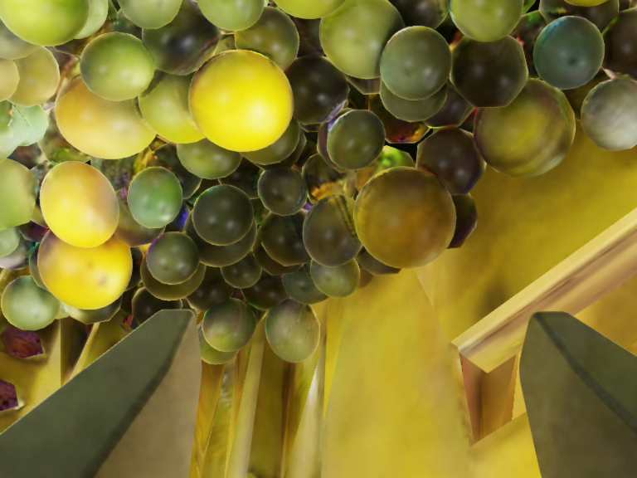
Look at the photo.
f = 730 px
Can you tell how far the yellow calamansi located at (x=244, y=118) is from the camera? 18.1 cm
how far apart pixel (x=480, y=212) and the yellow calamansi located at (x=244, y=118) 8.7 cm
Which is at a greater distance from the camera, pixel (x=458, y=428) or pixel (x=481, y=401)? Pixel (x=481, y=401)
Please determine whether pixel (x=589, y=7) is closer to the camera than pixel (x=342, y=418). Yes
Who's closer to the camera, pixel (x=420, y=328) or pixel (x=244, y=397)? Pixel (x=420, y=328)
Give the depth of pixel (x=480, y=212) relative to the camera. 23.0 cm
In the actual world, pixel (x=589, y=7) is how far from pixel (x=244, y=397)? 19.0 cm
